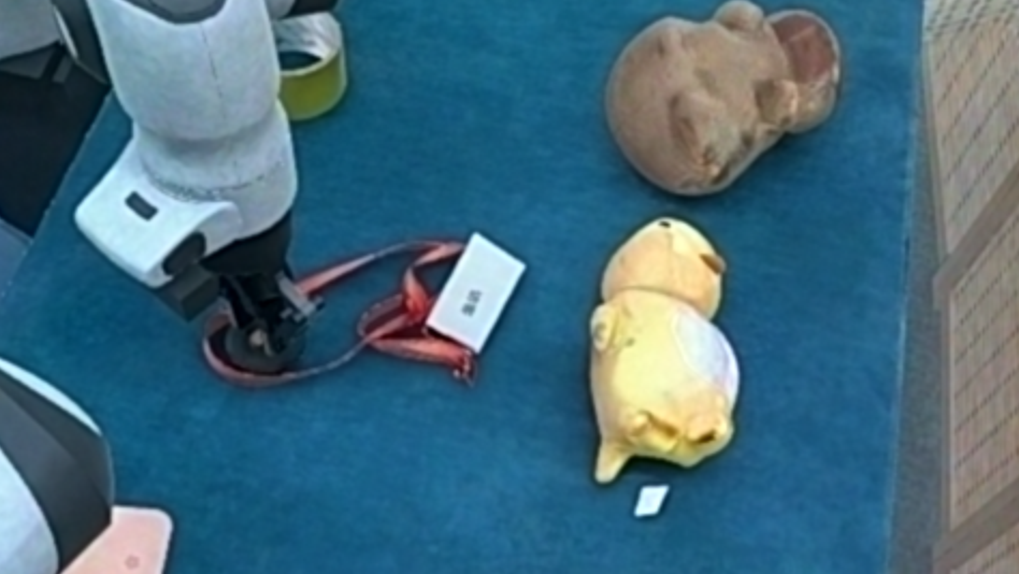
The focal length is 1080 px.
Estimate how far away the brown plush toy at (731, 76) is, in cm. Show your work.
Real size ≈ 20.6 cm
Endpoints: (623, 150), (819, 17)
Size in pixels = √((819 − 623)² + (150 − 17)²) = 237 px
Distance from the camera = focal length × real size / size in pixels = 1080 × 20.6 / 237 = 93.9 cm
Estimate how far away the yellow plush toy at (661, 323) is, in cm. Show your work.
Real size ≈ 18.8 cm
Endpoints: (656, 221), (668, 459)
Size in pixels = √((668 − 656)² + (459 − 221)²) = 238 px
Distance from the camera = focal length × real size / size in pixels = 1080 × 18.8 / 238 = 85.3 cm
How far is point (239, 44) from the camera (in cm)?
55.0
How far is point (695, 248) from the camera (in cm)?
84.5
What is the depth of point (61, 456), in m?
0.411
